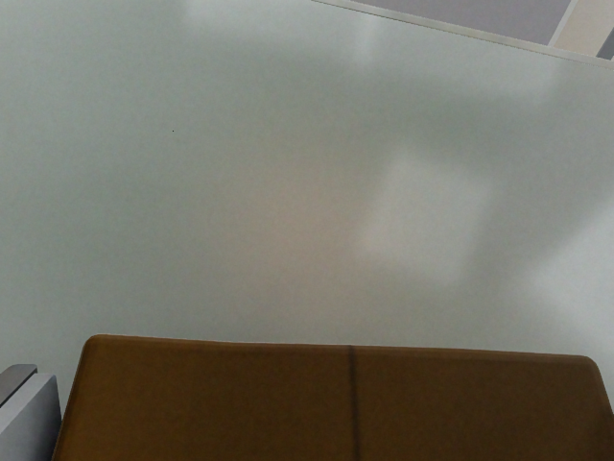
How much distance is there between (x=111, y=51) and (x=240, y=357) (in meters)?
0.175

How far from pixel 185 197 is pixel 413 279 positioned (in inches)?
3.05

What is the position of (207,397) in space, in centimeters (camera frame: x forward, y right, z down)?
(7.9, -1.5, 2.5)

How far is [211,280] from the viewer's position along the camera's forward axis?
15.6cm

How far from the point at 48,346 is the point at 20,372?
0.209 feet

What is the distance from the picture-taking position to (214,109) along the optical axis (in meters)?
0.200

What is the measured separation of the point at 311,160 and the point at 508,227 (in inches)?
2.81

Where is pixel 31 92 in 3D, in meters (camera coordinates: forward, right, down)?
(0.196, -0.101, -0.051)

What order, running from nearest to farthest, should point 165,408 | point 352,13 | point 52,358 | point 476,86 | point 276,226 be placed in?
point 165,408 → point 52,358 → point 276,226 → point 476,86 → point 352,13

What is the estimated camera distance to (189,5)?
0.787 ft

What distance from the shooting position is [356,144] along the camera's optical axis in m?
0.196

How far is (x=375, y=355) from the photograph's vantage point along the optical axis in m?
0.085

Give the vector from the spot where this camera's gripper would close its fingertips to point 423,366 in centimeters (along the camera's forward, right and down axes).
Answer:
(0.0, 1.2, -0.9)

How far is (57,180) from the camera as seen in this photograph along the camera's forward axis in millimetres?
172

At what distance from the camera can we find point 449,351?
0.087m

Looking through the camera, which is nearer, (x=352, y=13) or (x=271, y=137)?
(x=271, y=137)

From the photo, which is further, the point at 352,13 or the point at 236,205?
the point at 352,13

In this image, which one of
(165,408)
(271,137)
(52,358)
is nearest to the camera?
(165,408)

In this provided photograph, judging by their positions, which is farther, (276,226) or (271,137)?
(271,137)

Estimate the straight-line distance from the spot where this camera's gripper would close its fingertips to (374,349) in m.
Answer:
0.012

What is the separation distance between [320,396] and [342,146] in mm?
128

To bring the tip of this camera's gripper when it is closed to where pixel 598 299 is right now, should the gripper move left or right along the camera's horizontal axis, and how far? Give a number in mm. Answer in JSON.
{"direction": "right", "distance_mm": 84}

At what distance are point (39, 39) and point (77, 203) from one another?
90 millimetres

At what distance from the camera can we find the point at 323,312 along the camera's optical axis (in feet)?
0.503

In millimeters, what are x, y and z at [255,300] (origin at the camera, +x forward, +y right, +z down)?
(153, -15, 20)

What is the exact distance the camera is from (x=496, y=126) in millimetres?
211
